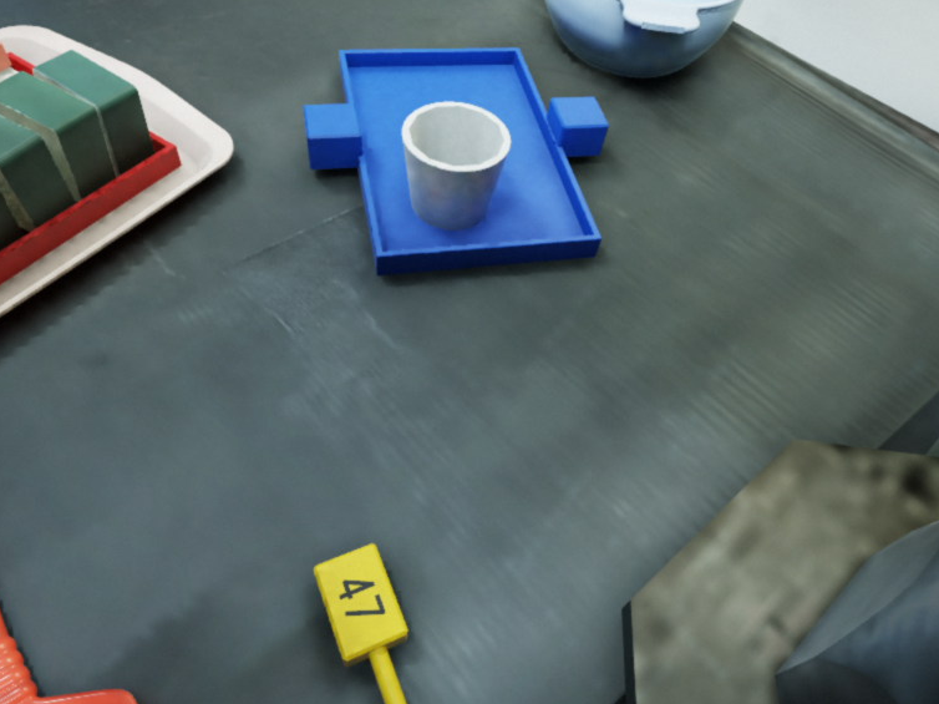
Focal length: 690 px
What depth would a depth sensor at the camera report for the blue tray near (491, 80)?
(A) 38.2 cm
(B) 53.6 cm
A
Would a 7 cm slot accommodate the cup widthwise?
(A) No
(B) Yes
B
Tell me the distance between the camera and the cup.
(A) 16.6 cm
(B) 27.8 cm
B
